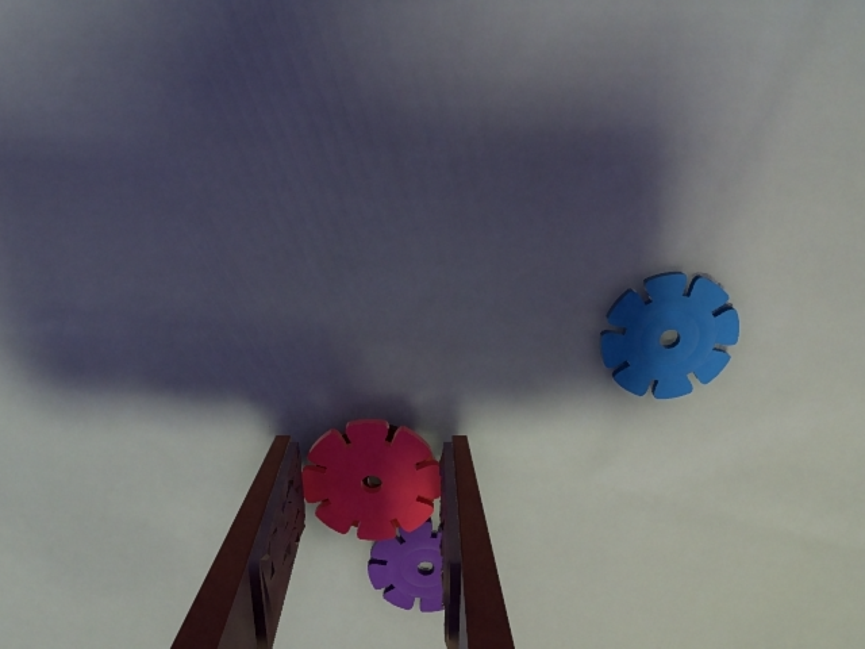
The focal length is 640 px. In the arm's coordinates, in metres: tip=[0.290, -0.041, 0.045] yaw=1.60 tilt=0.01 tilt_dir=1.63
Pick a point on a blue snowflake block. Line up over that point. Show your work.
Blue snowflake block: pixel (691, 340)
Going straight down, the gripper lands at: (376, 446)
Error right in the image ≈ 0.077 m
Error up in the image ≈ 0.030 m
Image right, in the arm's axes = (cos(yaw), sin(yaw)) = (cos(1.60), sin(1.60)) = (-0.029, 1.000)
Image up, in the arm's axes = (-sin(yaw), cos(yaw)) = (-1.000, -0.029)
Move = error right × image right + error up × image up = 0.077 × (-0.029, 1.000) + 0.030 × (-1.000, -0.029) = (-0.032, 0.076) m
Goal = tip + move = (0.290, -0.041) + (-0.032, 0.076) = (0.258, 0.035) m
Length of the move = √((-0.032)² + 0.076²) = 0.082 m
Lined up before moving (within 0.02 m)? 0.082 ≥ 0.02, so no
